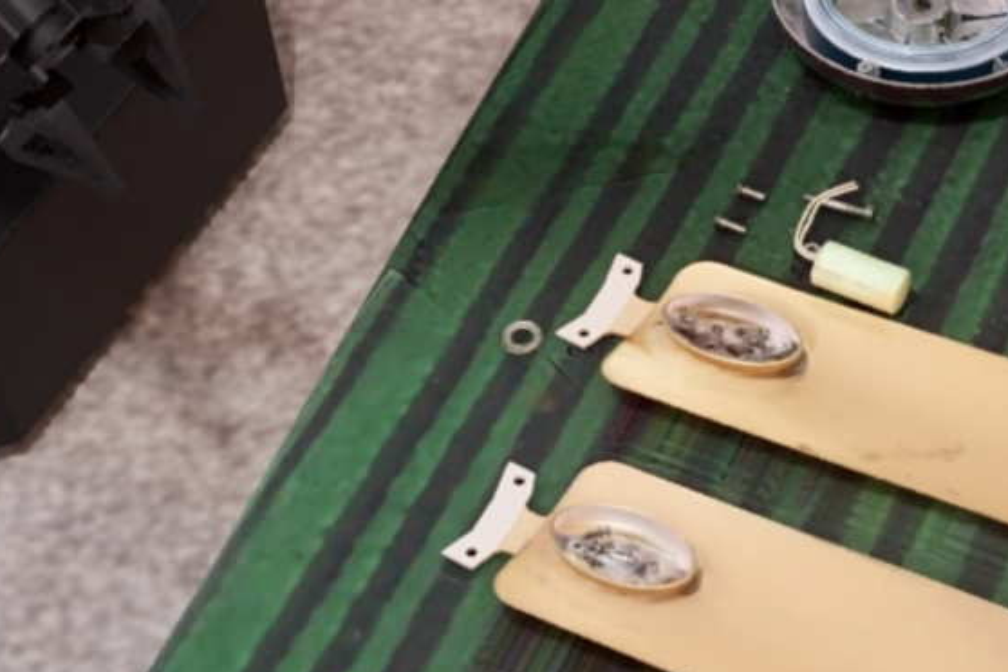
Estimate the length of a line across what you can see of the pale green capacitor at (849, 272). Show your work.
True size ≈ 5.8 cm
Endpoints: (815, 260), (906, 294)
Size in pixels = sqrt((906 - 815)^2 + (294 - 260)^2) = 97 px
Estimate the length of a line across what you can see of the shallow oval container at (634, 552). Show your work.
True size ≈ 8.8 cm
Endpoints: (549, 524), (695, 573)
Size in pixels = sqrt((695 - 549)^2 + (573 - 524)^2) = 154 px
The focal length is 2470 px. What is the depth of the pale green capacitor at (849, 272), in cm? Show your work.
Distance = focal length * true size / size in pixels = 2470 * 5.8 / 97 = 147.7 cm
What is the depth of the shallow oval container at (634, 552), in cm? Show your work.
Distance = focal length * true size / size in pixels = 2470 * 8.8 / 154 = 141.1 cm
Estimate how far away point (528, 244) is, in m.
1.506
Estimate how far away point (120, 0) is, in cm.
167.0
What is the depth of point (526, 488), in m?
1.391
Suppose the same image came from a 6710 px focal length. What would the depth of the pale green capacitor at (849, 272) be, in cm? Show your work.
Distance = focal length * true size / size in pixels = 6710 * 5.8 / 97 = 401.2 cm
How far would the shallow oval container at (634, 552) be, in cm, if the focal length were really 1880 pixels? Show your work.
Distance = focal length * true size / size in pixels = 1880 * 8.8 / 154 = 107.4 cm
